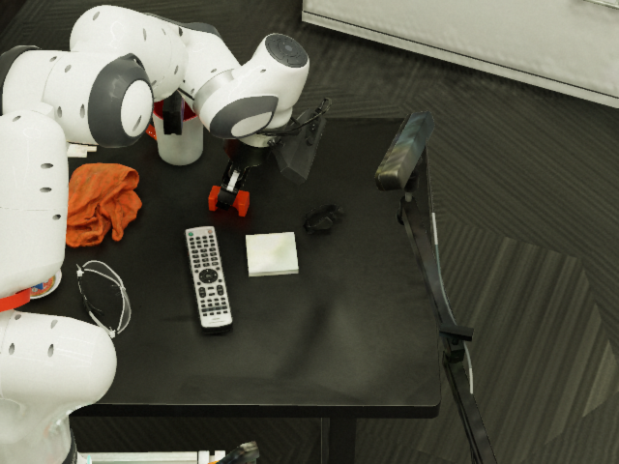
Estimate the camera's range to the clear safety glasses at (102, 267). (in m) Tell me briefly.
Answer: About 2.57 meters.
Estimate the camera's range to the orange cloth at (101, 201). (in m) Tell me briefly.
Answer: About 2.65 meters.
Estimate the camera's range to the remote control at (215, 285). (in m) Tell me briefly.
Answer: About 2.54 meters.
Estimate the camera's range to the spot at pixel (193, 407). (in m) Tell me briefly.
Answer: About 2.42 meters.
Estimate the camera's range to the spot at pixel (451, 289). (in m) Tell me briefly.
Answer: About 3.65 meters.
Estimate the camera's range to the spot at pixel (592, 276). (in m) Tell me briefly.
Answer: About 3.68 meters.
